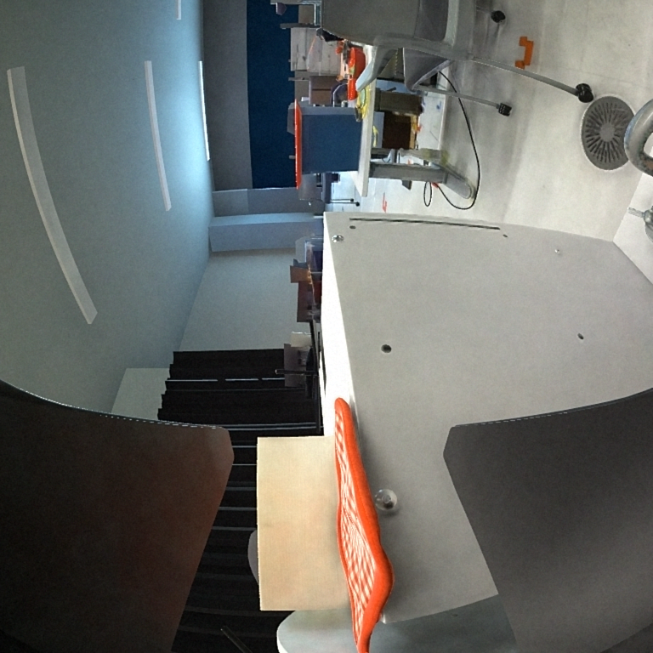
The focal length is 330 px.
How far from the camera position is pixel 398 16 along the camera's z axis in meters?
0.54

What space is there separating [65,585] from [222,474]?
0.06 metres

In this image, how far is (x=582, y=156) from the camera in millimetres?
689

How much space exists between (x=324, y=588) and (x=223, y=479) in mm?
166

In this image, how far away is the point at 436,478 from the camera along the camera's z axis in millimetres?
124

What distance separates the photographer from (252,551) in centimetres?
139.0

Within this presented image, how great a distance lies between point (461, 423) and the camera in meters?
0.14

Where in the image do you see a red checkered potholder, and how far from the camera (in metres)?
(363, 548), 0.108 metres

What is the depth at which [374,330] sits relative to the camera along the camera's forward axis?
7.16 inches

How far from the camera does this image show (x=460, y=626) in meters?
0.12

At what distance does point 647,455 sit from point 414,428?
0.12 metres

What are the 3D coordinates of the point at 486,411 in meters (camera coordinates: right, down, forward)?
(0.080, 0.042, 0.146)

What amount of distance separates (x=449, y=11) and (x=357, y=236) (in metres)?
0.85

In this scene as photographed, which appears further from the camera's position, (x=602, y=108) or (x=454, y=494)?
(x=602, y=108)

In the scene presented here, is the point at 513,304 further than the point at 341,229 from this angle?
No

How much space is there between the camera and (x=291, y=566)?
0.18 meters

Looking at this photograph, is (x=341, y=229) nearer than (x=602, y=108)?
Yes

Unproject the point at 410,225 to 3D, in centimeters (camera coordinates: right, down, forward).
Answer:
(7.2, -8.7, 26.9)
